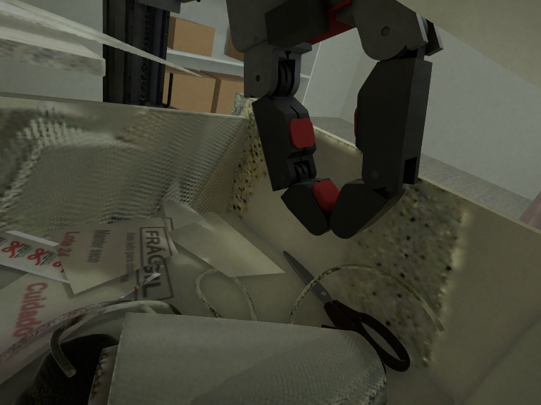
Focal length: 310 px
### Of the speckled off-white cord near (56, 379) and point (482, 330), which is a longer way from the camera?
point (482, 330)

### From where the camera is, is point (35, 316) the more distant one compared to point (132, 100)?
no

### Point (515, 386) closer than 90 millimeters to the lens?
no

